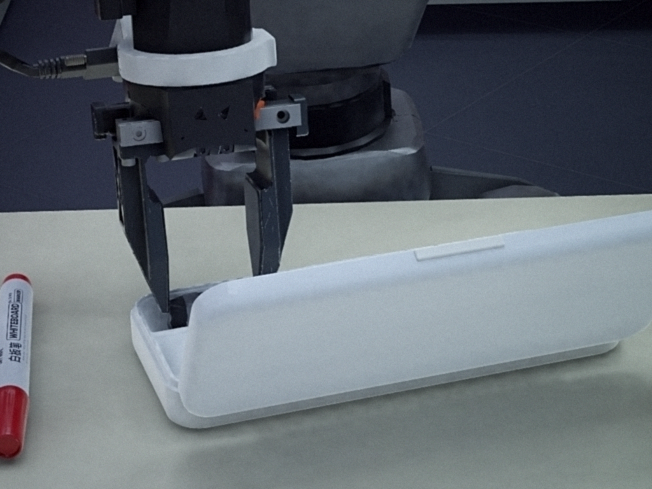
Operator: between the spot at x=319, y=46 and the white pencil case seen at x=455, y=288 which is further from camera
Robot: The spot at x=319, y=46
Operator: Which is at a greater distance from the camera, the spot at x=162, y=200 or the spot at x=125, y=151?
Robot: The spot at x=162, y=200
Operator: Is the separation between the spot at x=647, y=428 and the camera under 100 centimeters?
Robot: Yes
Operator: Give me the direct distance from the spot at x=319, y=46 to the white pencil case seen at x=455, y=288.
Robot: 36.4 centimeters
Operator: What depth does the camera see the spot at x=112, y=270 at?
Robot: 91.4 centimeters
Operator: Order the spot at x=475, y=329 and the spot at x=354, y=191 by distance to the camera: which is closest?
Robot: The spot at x=475, y=329
